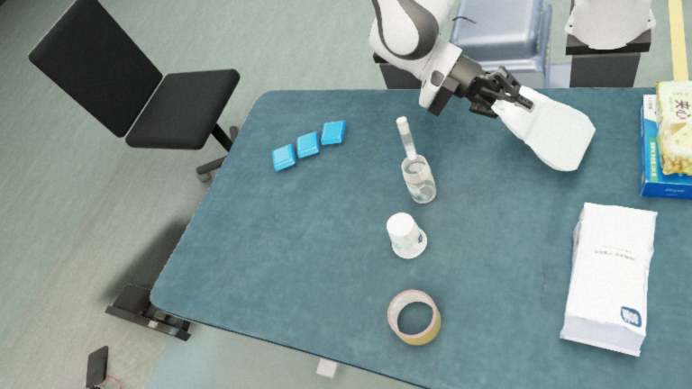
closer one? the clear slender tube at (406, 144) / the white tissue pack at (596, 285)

The white tissue pack is in front.

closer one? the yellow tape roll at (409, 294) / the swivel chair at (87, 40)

The yellow tape roll is in front.

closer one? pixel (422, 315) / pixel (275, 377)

Pixel (422, 315) is in front.

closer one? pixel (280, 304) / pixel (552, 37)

Pixel (280, 304) is in front.

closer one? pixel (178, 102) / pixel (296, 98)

Pixel (296, 98) is in front.

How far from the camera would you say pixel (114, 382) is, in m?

Looks like 1.90 meters.

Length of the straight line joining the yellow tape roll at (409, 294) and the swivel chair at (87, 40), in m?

Around 1.73 meters, point to point.

